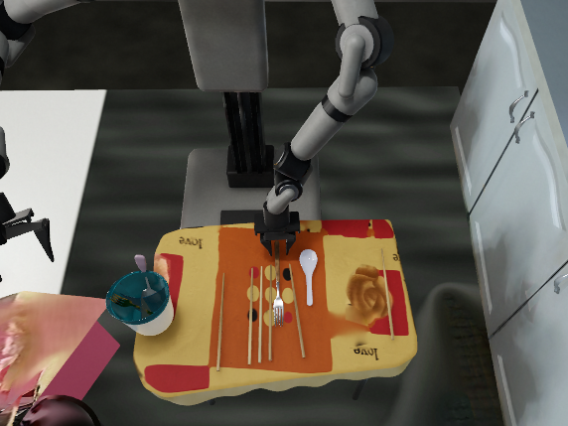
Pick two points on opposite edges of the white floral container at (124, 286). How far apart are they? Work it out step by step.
Actual span ≈ 14.4 cm
Edge pixels: (115, 282), (172, 318)
Apparent span = sqrt((172 - 115)^2 + (318 - 282)^2) = 67 px
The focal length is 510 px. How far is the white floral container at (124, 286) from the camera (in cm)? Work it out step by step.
Distance from the camera = focal length * actual span / apparent span = 510 * 14.4 / 67 = 109.6 cm
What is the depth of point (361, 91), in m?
0.895
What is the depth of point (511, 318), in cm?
145.7
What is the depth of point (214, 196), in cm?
174.3
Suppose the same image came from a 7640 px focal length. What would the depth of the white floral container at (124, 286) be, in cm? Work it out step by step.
Distance from the camera = focal length * actual span / apparent span = 7640 * 14.4 / 67 = 1642.0 cm
